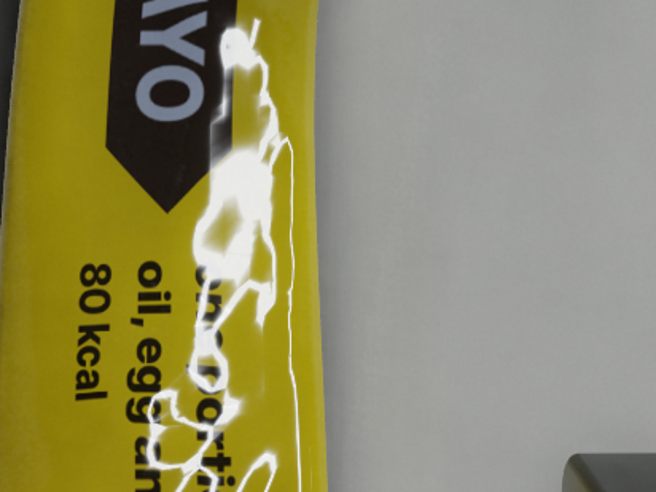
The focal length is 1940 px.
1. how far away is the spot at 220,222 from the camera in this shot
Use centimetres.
Approx. 16.3 cm
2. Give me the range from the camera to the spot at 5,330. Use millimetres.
Approx. 158 mm
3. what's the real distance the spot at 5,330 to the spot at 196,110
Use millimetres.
Approx. 26 mm
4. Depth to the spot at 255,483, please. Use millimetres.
Approx. 154 mm
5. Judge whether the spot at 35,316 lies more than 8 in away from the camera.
No
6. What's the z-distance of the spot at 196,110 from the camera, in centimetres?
Approx. 16.7 cm
